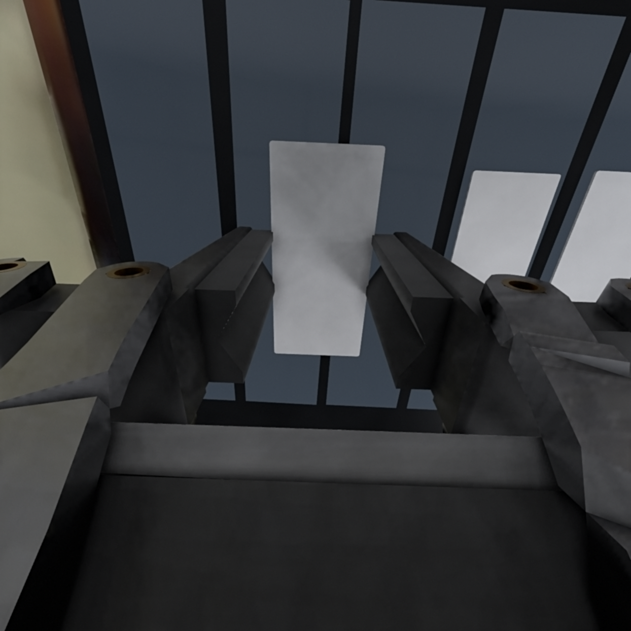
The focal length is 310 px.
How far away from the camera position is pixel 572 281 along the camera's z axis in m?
0.140

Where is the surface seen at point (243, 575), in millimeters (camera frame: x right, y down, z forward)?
(-4, 15, 18)

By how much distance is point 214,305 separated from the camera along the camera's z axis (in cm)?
5.9

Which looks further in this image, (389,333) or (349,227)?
(349,227)

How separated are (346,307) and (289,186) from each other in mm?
46

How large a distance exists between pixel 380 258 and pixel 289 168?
3.9cm

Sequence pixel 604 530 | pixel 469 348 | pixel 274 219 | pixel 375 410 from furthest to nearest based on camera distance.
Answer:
pixel 375 410
pixel 274 219
pixel 469 348
pixel 604 530

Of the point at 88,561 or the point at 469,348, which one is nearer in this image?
the point at 88,561

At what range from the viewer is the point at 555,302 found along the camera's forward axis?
0.043 metres

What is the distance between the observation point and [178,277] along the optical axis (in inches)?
2.37

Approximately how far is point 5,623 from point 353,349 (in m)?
0.115

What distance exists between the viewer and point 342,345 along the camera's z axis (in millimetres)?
123

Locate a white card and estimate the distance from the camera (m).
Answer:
(337, 232), 0.103 m

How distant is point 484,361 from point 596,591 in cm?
3.5

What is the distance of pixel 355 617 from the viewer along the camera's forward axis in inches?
0.64

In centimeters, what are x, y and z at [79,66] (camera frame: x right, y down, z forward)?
(-8.3, -8.8, 11.1)

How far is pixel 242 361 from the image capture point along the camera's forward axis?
68 millimetres

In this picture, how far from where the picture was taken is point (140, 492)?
0.072 feet
